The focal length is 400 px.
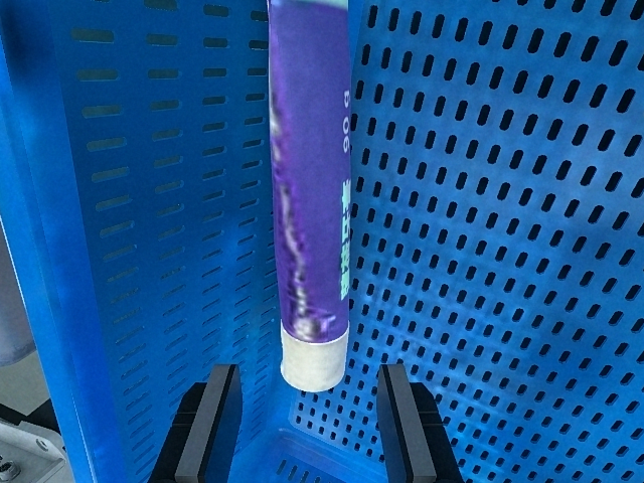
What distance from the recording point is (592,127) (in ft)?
0.414

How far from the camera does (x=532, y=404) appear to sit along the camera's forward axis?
17.6 cm

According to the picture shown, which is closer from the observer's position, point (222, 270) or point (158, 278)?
point (158, 278)

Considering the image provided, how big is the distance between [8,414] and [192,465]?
1.533ft

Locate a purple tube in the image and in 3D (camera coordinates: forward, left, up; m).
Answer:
[309, 207], at (0.135, 0.004, 0.011)

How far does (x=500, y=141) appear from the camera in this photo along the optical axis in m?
0.137

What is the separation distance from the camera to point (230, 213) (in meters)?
0.139

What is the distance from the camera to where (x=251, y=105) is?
0.126 metres

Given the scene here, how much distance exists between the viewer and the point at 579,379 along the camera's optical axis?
0.535 ft

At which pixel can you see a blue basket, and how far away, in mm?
(8, 85), 73 mm

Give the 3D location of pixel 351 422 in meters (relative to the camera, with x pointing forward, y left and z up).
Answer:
(0.224, -0.017, -0.102)

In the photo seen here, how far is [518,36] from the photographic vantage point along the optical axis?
0.405 ft

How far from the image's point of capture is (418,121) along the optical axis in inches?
5.70

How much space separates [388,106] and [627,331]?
121 mm

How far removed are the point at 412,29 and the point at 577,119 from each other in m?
0.061

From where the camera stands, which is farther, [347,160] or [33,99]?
[347,160]

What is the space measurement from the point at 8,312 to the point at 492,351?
0.411 m

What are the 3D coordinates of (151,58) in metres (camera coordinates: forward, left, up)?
(0.093, 0.040, 0.043)

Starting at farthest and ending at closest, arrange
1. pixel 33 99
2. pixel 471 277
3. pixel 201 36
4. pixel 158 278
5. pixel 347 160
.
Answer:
pixel 471 277 → pixel 347 160 → pixel 158 278 → pixel 201 36 → pixel 33 99
